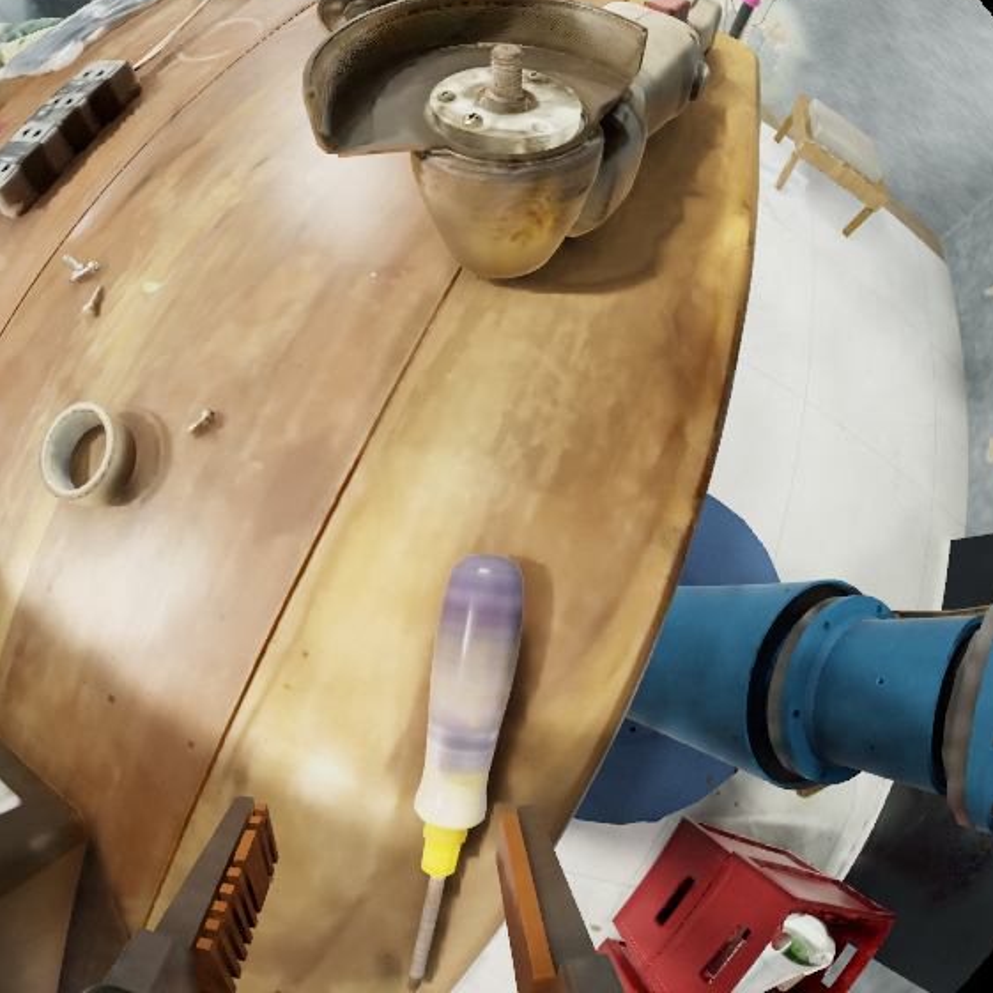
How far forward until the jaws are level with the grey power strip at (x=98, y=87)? Around 15.0 centimeters
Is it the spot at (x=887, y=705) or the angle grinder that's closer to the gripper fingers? The angle grinder
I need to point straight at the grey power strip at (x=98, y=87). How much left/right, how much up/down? Left 19.5 centimeters, up 30.2 centimeters
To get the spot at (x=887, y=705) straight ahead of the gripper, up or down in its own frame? Down
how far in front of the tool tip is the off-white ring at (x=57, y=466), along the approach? Around 9.6 centimeters
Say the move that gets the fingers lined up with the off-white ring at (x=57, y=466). Left 14.2 centimeters, up 6.7 centimeters
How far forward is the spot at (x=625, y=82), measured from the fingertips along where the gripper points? Around 7.8 centimeters
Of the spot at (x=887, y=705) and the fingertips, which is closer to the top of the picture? The spot at (x=887, y=705)
